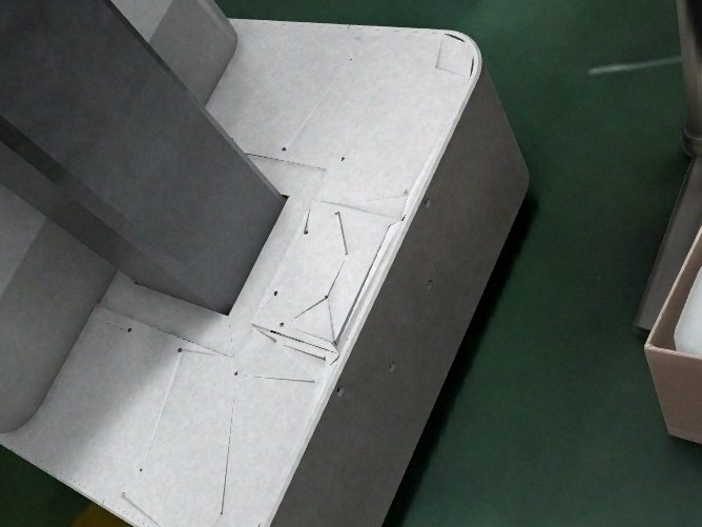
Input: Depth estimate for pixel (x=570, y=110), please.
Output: It's 937 mm away.
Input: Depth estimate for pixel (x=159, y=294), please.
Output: About 734 mm from the camera.
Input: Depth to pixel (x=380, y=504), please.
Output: Approximately 734 mm.
